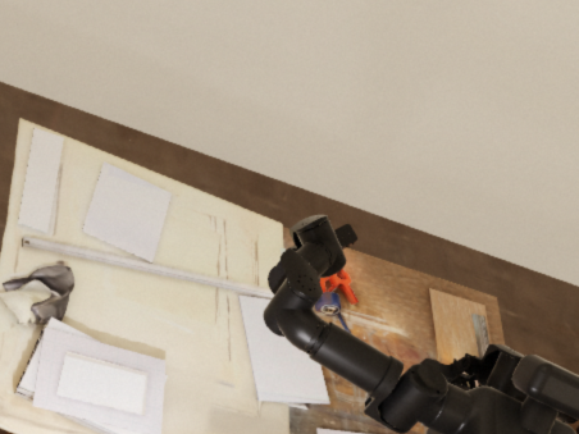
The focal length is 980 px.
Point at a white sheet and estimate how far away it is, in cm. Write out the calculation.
Location: (135, 210)
Opposite edges: (92, 196), (162, 227)
Size in pixels = √((162 - 92)² + (227 - 196)²) = 77 px
Physical size ≈ 20.0 cm
Depth = focal length · physical size / size in pixels = 980 · 20.0 / 77 = 254.5 cm
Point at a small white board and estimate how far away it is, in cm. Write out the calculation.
Location: (82, 382)
Opposite edges: (61, 373), (145, 393)
Size in pixels = √((145 - 61)² + (393 - 373)²) = 86 px
Physical size ≈ 19.8 cm
Depth = focal length · physical size / size in pixels = 980 · 19.8 / 86 = 225.6 cm
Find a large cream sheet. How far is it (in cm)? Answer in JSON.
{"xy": [212, 387], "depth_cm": 236.7}
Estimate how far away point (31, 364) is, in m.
2.153
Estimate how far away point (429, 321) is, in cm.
280.7
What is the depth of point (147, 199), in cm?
260.7
